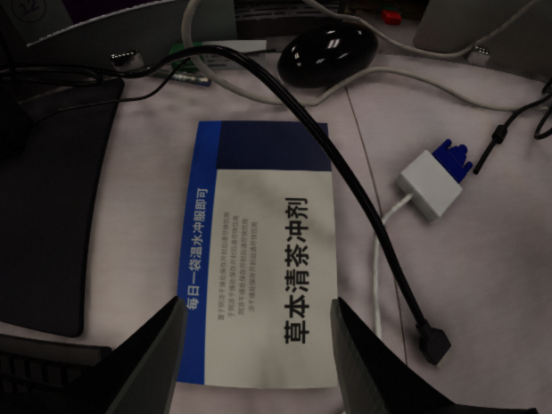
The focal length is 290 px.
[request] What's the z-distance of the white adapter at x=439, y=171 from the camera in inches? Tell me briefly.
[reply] I'd estimate 8.2 inches.
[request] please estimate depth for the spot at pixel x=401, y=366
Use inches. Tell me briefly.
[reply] 2.6 inches.
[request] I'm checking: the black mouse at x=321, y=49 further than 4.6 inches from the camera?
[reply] yep
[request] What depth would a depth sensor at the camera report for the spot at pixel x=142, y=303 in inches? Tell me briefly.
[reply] It's roughly 7.2 inches from the lens.
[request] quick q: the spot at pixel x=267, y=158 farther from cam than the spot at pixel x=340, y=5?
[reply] nope
